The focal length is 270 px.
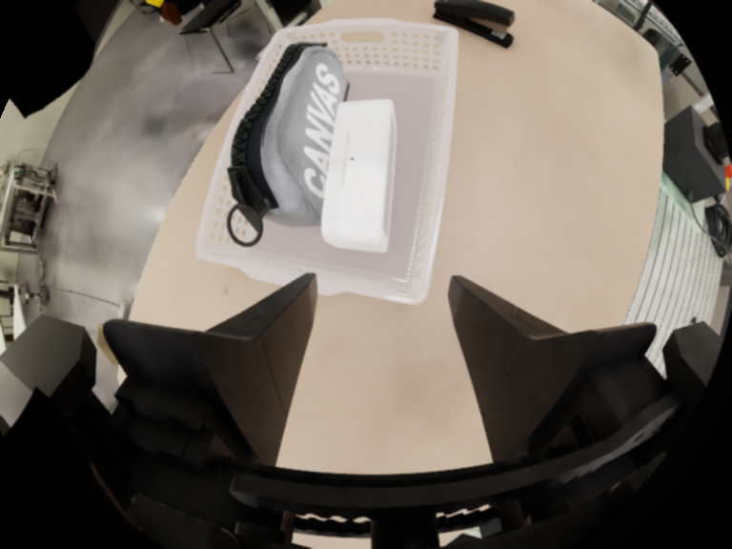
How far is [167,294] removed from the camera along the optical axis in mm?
317

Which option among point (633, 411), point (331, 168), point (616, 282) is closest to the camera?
point (633, 411)

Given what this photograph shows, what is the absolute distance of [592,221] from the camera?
0.776 feet

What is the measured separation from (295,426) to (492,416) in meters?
0.275

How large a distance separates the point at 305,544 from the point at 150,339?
476 millimetres

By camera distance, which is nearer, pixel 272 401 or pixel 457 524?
pixel 457 524

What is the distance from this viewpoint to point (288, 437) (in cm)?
28.1

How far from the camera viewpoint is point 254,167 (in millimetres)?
200

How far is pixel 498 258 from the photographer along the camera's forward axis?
25.5 cm

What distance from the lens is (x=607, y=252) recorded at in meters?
0.232

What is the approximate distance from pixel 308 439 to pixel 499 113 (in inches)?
17.53

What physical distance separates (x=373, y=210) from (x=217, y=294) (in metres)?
0.224

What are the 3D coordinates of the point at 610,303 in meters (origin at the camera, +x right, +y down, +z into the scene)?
(0.285, 0.034, 0.229)

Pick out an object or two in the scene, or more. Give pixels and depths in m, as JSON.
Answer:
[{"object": "black stapler", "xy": [484, 14], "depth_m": 0.222}, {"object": "gray pouch", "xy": [285, 160], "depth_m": 0.214}, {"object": "white box", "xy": [344, 205], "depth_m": 0.205}]

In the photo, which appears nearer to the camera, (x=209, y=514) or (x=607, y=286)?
(x=209, y=514)

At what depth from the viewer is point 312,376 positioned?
0.916 ft

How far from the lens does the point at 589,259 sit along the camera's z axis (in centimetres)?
23.6

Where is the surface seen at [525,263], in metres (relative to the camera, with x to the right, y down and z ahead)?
(0.164, -0.011, 0.249)
